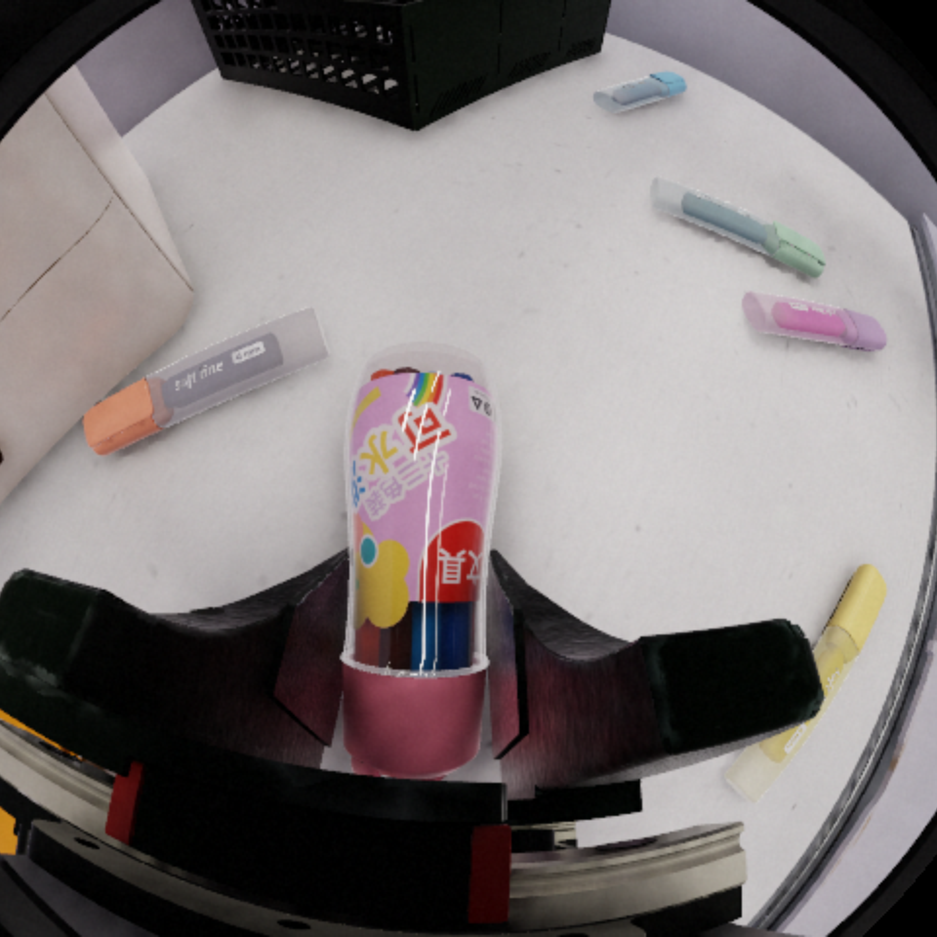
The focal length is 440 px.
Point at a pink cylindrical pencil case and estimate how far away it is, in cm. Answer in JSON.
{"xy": [397, 422], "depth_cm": 11.6}
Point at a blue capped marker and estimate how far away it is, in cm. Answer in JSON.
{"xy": [633, 96], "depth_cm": 21.0}
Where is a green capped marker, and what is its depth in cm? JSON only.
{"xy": [746, 227], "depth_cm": 17.4}
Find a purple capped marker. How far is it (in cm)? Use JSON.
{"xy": [793, 321], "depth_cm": 15.6}
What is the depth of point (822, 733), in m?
0.121
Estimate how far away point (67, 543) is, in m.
0.162
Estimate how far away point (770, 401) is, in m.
0.164
